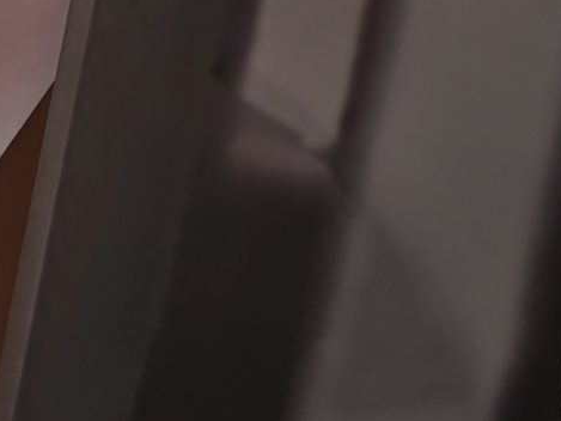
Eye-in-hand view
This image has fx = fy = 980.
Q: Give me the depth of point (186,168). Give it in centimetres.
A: 9cm.
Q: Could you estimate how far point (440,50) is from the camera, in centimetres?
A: 9cm.
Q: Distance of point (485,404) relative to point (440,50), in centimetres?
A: 4cm.
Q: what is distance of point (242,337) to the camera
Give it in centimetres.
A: 9cm.
